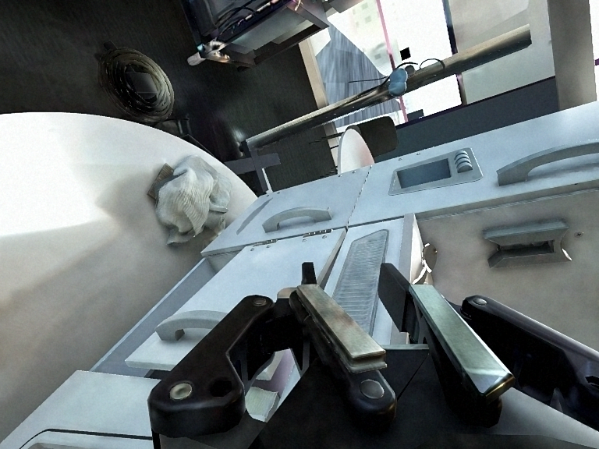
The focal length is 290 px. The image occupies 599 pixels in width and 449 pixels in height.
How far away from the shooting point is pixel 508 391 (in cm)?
8.0

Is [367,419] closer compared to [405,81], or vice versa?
[367,419]

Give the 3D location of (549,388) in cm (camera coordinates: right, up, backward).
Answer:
(8.8, -5.8, -10.3)

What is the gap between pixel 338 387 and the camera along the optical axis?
0.07 meters

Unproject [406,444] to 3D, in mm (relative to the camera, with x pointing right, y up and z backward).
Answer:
(24, -48, -64)

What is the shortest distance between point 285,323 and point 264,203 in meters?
0.57

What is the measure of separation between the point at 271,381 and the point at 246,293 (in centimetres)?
22.7

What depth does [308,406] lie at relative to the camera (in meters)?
0.07

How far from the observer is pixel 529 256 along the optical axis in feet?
1.05

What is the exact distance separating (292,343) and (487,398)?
2.94 inches

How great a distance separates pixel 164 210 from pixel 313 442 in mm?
552

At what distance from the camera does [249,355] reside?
120 mm

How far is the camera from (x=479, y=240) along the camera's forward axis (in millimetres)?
351

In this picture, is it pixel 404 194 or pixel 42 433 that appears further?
pixel 404 194

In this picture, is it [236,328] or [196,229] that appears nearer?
[236,328]

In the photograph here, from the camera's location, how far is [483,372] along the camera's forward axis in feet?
0.22

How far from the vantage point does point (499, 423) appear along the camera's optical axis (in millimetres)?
69
